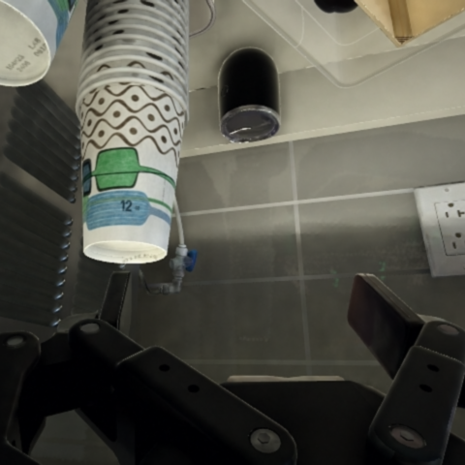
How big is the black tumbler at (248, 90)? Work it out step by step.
Physical span ≈ 12.6 cm
Opposite edges: (247, 47), (250, 142)
Span in pixels = sqrt((250 - 247)^2 + (142 - 47)^2) = 95 px
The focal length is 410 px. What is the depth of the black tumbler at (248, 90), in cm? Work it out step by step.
Depth = focal length * physical span / span in pixels = 410 * 12.6 / 95 = 54.4 cm
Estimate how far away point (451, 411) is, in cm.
8.1
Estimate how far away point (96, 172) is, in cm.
27.7
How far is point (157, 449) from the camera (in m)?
0.079
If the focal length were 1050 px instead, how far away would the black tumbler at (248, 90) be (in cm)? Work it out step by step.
Depth = focal length * physical span / span in pixels = 1050 * 12.6 / 95 = 139.3 cm
